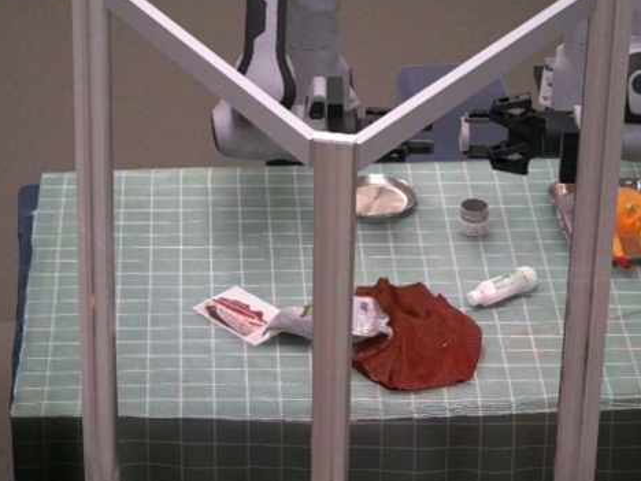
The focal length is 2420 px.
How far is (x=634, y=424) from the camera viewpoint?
3.484m

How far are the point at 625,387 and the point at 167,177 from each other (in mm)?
917

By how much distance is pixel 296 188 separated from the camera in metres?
3.990

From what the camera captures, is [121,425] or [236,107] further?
[121,425]

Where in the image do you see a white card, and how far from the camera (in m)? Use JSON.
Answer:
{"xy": [243, 317], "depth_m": 3.647}

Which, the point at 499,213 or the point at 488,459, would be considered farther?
the point at 499,213

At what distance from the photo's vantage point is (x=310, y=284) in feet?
12.255

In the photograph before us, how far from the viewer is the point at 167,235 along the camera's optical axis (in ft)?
12.649

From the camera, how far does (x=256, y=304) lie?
3.678m

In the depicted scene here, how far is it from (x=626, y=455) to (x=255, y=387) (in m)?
0.546

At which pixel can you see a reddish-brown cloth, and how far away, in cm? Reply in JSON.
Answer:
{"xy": [428, 336], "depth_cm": 358.3}

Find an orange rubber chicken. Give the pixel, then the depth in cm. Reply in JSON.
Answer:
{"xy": [627, 224], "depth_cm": 379.8}

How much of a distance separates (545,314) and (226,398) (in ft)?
1.739

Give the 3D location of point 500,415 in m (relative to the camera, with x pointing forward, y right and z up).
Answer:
(3.461, 0.257, -0.251)

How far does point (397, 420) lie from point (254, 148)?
54.4 centimetres

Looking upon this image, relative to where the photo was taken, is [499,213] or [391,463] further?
[499,213]

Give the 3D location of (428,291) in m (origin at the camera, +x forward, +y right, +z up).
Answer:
(3.716, 0.165, -0.078)

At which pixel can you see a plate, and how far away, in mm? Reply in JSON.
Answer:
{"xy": [389, 200], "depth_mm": 3956}

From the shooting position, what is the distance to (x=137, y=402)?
11.318 ft

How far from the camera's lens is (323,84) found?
3.744 meters

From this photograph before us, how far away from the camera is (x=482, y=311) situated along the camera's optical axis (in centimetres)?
367.3
